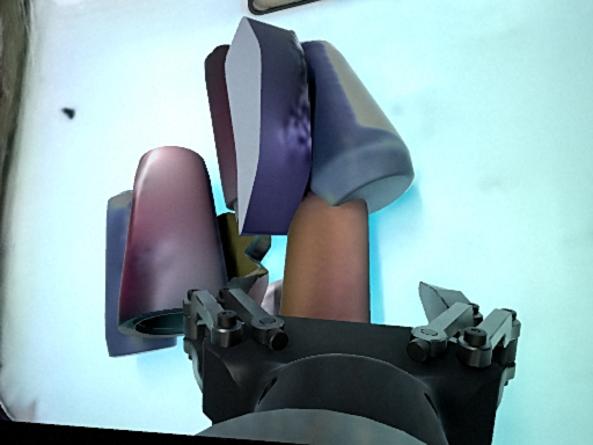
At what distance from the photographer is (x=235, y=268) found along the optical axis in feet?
0.821

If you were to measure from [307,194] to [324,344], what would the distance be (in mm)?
107

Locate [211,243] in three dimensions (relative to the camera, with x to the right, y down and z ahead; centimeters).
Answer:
(-4.8, 1.2, 22.4)

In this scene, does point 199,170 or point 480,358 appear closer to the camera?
point 480,358

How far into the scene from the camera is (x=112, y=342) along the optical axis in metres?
0.237

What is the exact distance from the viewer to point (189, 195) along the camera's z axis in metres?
0.231

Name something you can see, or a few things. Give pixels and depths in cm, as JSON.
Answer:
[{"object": "tapered cylinder", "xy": [337, 100], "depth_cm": 21.5}, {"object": "dusky pink cylinder", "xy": [166, 176], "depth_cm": 23.3}, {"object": "dark purple block", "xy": [278, 101], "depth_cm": 20.1}]

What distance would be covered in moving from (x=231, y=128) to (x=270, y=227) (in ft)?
0.237

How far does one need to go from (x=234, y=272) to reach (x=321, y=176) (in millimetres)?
86

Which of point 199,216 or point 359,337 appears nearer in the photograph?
point 359,337

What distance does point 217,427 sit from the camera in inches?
2.19

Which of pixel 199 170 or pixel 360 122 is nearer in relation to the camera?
pixel 360 122

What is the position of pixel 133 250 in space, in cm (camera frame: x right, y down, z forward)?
(-8.7, 1.5, 21.3)

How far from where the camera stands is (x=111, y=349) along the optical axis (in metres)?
0.238

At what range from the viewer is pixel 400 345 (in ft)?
0.433

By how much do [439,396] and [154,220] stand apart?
0.167 m

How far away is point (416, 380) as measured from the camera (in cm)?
10.0

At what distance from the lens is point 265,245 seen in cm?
26.0
